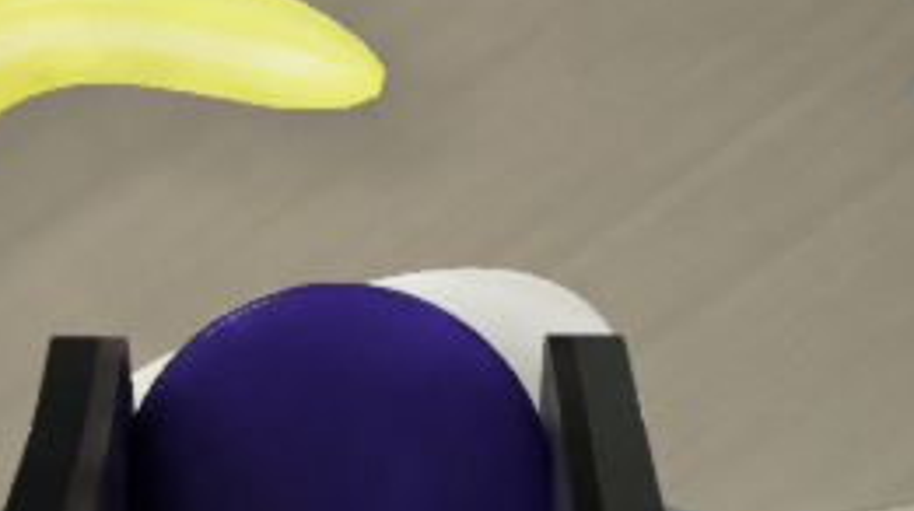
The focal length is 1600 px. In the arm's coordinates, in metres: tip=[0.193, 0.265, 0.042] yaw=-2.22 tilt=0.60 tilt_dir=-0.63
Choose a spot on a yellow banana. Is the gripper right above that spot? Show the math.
Yellow banana: at (50, 8)
Where the gripper would land: (341, 412)
Offset right in the picture ≈ -0.087 m
Offset up in the picture ≈ 0.110 m
Picture right, in the arm's axes = (cos(yaw), sin(yaw)) = (cos(-2.22), sin(-2.22)) = (-0.605, -0.797)
Picture up, in the arm's axes = (-sin(yaw), cos(yaw)) = (0.797, -0.605)
Move = offset right × picture right + offset up × picture up = -0.087 × (-0.605, -0.797) + 0.110 × (0.797, -0.605) = (0.140, 0.003) m
Target = tip + move = (0.193, 0.265) + (0.140, 0.003) = (0.333, 0.268) m
Length of the move = √(0.140² + 0.003²) = 0.140 m
Lined up (within 0.02 m)? 0.140 ≥ 0.02, so no
